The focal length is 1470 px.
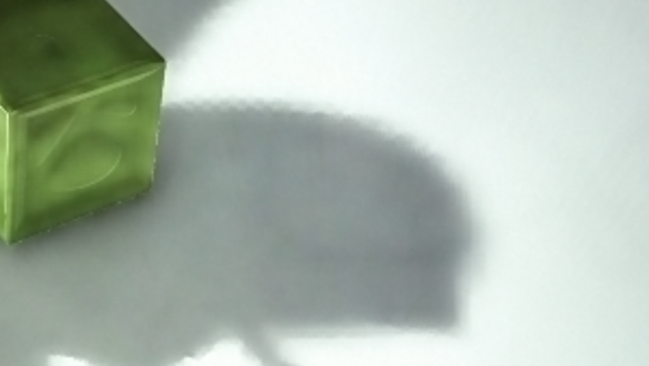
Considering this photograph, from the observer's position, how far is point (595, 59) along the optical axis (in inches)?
22.77

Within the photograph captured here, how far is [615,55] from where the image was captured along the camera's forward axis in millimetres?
583

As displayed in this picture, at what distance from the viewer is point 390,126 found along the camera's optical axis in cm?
52.5

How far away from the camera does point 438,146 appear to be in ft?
1.710

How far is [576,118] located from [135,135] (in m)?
0.176

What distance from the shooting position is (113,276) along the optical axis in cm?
44.7

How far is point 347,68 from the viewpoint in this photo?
546 millimetres

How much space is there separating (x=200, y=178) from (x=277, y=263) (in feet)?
0.144

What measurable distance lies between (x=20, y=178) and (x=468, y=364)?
0.476ft

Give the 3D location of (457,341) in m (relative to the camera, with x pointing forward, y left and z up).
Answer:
(0.452, -0.041, -0.048)

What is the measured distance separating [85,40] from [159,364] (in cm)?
10.2

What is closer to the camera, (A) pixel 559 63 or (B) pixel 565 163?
(B) pixel 565 163

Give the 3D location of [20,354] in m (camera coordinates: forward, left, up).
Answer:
(0.417, 0.087, -0.049)

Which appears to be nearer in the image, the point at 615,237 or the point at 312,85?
the point at 615,237

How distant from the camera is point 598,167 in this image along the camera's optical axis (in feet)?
1.732

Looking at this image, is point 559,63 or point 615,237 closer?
point 615,237

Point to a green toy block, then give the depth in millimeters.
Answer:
(85, 89), 427 millimeters

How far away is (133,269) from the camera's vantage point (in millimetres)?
450
